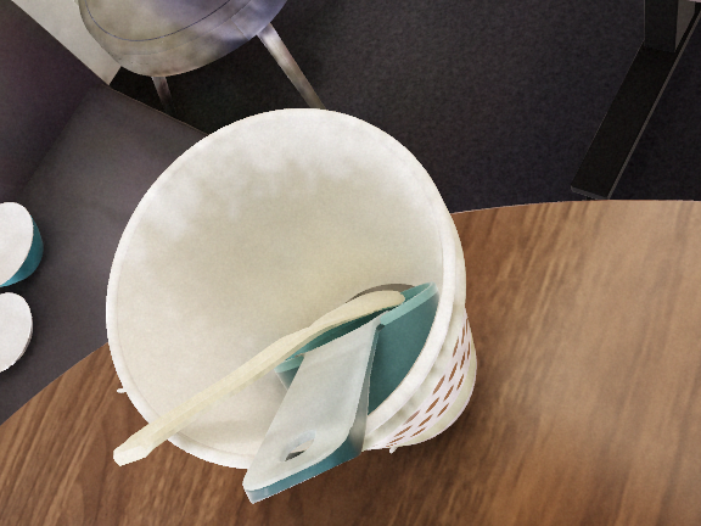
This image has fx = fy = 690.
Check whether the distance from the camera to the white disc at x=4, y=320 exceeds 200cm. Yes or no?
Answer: No.
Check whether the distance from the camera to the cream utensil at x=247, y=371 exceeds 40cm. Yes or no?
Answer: No.
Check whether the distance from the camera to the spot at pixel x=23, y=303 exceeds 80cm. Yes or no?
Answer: Yes.
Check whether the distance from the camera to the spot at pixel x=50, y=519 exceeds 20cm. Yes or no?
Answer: Yes.
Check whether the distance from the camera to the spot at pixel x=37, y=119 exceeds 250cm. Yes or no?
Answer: No.
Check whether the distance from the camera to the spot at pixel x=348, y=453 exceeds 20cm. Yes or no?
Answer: No.
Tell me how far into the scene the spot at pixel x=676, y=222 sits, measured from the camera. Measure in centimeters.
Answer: 25.0cm.
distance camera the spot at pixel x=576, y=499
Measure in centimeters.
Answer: 23.3cm.
